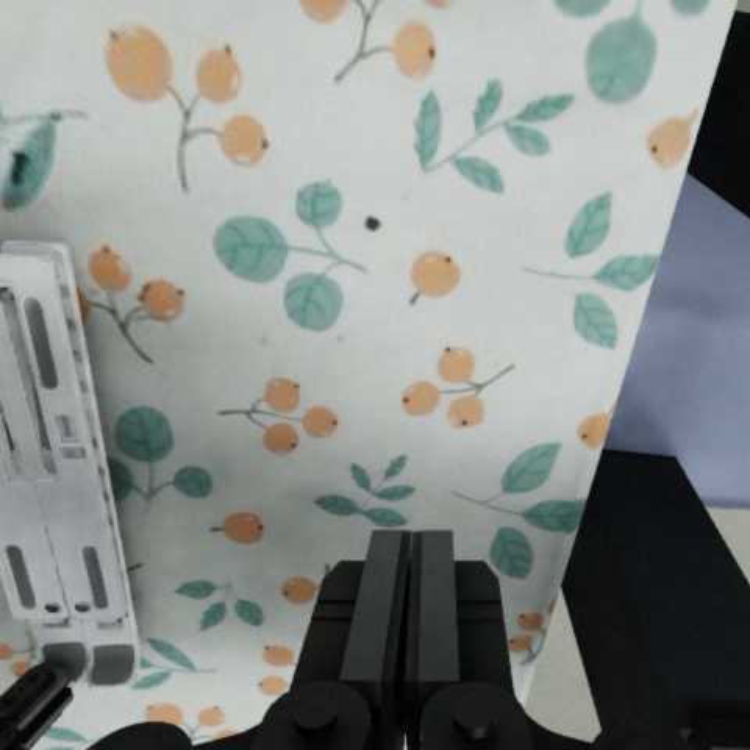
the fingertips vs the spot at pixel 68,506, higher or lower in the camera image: lower
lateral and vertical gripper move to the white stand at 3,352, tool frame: 198 mm left and 26 mm down
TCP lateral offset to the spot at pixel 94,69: 142 mm left
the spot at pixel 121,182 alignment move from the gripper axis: 142 mm left and 48 mm up
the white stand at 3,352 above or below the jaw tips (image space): above
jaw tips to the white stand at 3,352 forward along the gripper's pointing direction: 215 mm
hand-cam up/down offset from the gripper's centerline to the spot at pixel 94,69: 94 mm up
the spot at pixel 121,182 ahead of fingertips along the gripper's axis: 236 mm
